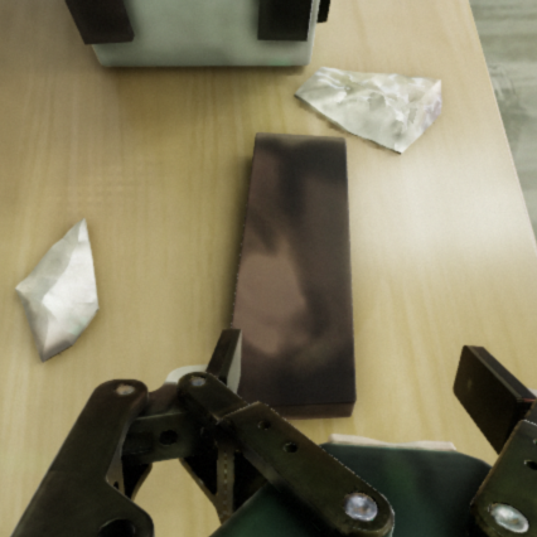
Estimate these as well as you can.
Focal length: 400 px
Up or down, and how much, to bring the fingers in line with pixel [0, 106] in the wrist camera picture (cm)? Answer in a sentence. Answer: Moving 10.4 cm up aligns it.
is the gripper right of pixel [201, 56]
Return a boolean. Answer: true
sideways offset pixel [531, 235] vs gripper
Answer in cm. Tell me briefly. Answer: Something like 11.9 cm to the right.
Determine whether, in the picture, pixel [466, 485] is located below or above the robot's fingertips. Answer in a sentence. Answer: In the picture, pixel [466, 485] is below the robot's fingertips.
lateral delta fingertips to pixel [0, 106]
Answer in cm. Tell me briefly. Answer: Estimate: 20.0 cm to the left.
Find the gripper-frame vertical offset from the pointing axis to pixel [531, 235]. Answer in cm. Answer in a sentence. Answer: Move 3.2 cm up.
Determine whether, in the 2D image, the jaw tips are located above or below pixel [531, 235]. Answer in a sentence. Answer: In the 2D image, the jaw tips are below pixel [531, 235].
